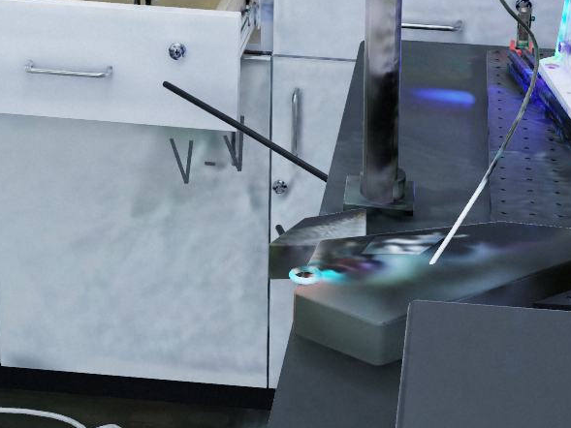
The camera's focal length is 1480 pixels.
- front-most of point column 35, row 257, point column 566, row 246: Point column 566, row 246
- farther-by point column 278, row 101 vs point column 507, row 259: 0.89 m
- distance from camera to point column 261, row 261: 2.23 m
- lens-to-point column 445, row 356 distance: 0.99 m
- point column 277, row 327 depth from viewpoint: 2.28 m
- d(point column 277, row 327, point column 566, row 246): 1.07 m
